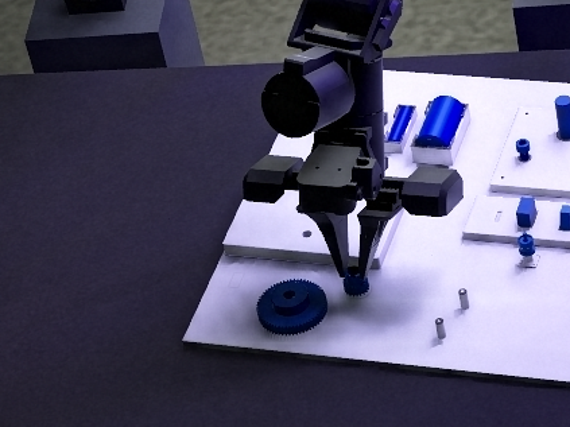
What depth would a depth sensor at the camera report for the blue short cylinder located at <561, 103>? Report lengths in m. 2.59
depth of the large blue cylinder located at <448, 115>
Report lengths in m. 2.64
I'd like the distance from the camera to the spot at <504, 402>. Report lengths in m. 2.40
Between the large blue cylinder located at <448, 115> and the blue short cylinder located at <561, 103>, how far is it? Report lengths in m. 0.11
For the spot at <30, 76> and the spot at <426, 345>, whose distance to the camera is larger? spot at <30, 76>
